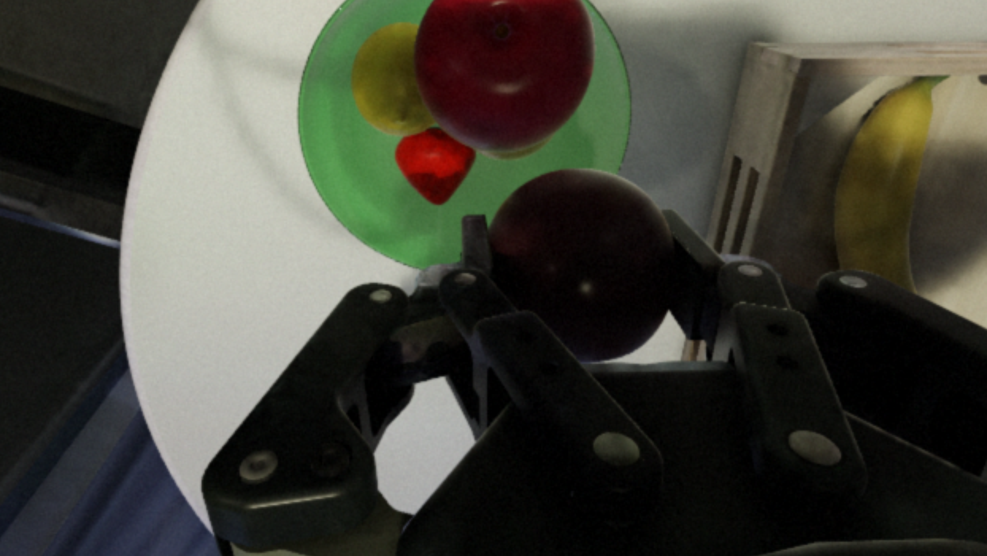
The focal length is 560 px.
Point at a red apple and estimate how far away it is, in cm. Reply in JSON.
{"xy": [522, 38], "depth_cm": 20.9}
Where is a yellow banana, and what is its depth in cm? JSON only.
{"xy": [902, 119], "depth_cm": 30.9}
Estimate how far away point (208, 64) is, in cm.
32.8
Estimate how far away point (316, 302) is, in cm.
39.9
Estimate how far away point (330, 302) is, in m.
0.399
